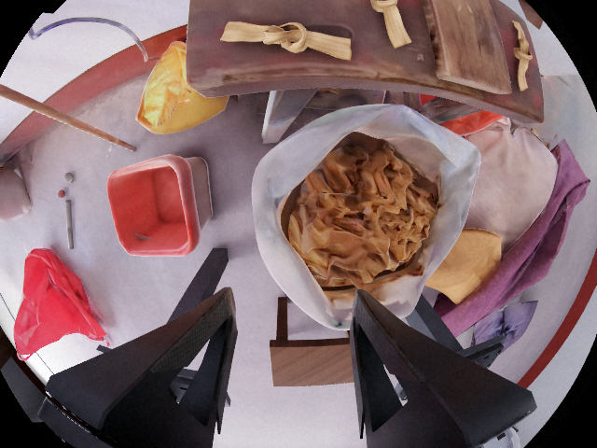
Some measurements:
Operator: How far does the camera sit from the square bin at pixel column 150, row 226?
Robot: 51.1 cm
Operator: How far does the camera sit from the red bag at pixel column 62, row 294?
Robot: 59.2 cm
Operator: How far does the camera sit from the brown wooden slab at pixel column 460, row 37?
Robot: 9.7 cm
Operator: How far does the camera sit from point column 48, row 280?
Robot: 55.6 cm
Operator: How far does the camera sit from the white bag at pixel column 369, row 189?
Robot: 30.8 cm
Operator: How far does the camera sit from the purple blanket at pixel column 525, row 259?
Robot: 40.6 cm
